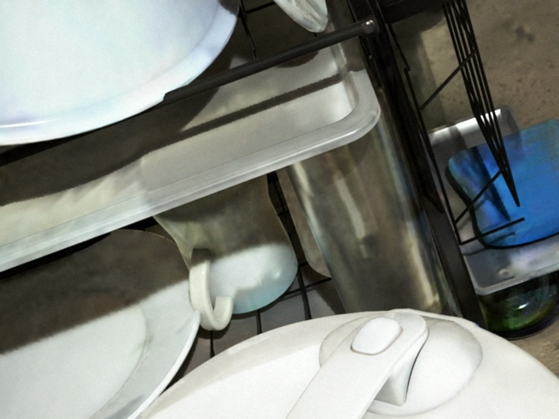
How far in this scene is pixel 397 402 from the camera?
615 mm

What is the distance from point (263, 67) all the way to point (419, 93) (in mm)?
368

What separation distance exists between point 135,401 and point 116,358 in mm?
79

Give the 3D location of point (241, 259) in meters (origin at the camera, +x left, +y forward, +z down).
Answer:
(0.027, 0.947, 0.036)

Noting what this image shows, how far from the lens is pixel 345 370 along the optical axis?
0.601m

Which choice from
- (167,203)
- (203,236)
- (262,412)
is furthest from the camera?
(203,236)

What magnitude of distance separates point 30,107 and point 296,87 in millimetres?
183

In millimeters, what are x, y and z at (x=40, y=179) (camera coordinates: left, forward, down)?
(149, 818, -19)

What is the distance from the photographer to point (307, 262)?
1.006 metres

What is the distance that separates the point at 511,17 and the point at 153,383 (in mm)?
402

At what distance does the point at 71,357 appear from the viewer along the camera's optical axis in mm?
987

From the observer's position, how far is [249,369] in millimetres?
659

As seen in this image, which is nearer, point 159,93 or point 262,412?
point 262,412

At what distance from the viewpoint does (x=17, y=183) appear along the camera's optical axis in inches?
32.39

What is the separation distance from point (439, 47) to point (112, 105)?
40.2 centimetres

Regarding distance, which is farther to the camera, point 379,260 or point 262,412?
point 379,260

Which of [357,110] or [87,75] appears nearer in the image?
[87,75]

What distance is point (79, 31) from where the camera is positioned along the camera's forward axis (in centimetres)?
68.3

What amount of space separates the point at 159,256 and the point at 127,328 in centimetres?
6.4

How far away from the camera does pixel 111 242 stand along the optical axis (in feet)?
3.471

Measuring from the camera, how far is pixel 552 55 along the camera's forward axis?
1.055 meters

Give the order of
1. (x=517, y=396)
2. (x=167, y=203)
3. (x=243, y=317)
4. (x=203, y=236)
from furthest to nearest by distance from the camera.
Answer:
(x=243, y=317) → (x=203, y=236) → (x=167, y=203) → (x=517, y=396)

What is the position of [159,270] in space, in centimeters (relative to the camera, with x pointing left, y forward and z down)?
(9.2, 100.6, 4.7)
